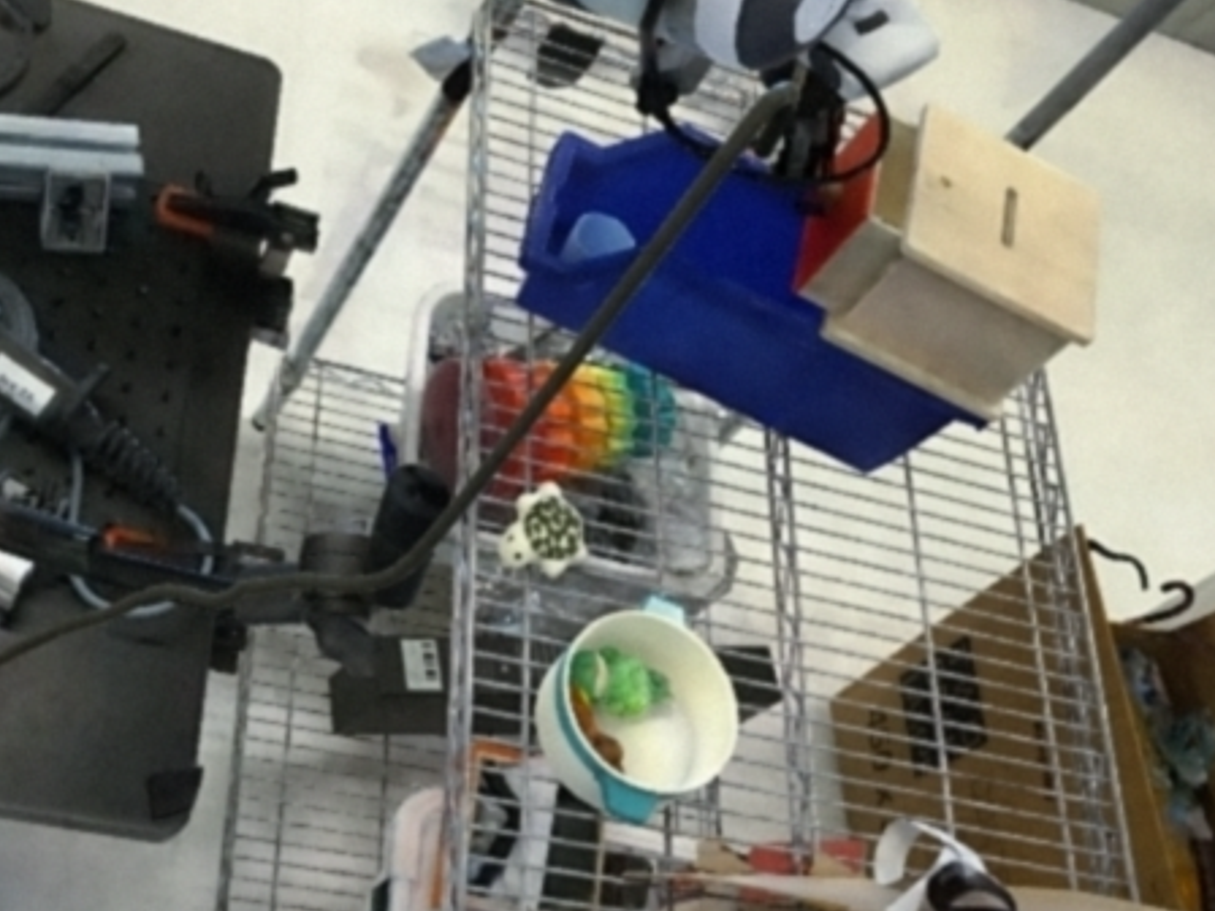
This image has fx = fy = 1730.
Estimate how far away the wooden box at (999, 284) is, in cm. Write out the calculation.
Real size ≈ 20.6 cm
Opposite edges: (827, 192), (1095, 336)
Size in pixels = sqrt((1095 - 827)^2 + (336 - 192)^2) = 304 px
Depth = focal length * real size / size in pixels = 1730 * 20.6 / 304 = 117.2 cm
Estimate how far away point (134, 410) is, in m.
1.086
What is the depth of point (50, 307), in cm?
109.8
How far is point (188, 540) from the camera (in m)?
1.024
